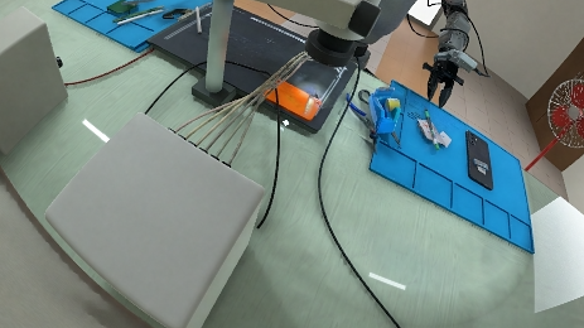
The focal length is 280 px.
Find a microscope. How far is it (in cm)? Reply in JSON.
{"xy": [352, 3], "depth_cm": 29.3}
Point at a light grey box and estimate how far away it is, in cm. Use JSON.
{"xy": [128, 217], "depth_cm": 15.7}
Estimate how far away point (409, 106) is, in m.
0.61
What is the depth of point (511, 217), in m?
0.51
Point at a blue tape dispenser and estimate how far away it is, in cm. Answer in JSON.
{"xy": [385, 124], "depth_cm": 48.6}
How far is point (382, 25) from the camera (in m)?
0.62
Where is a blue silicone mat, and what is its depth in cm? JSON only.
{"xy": [449, 179], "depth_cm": 50.4}
